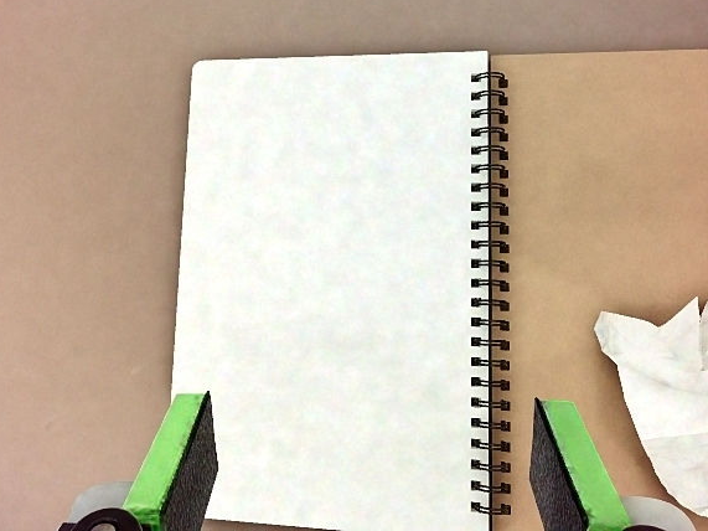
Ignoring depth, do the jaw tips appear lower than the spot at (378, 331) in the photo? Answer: Yes.
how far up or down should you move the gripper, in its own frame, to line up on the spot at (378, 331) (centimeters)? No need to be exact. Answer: 4 cm down.
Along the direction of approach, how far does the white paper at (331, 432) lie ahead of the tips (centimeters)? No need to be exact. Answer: About 9 cm.
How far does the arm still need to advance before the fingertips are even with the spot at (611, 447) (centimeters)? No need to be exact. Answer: About 9 cm.
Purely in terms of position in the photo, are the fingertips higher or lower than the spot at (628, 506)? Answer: Higher.
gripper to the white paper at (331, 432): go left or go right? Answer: Left.
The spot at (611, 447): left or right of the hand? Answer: Right.
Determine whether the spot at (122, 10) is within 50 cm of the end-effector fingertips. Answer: Yes.
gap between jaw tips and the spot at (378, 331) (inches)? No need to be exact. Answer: About 5 in.
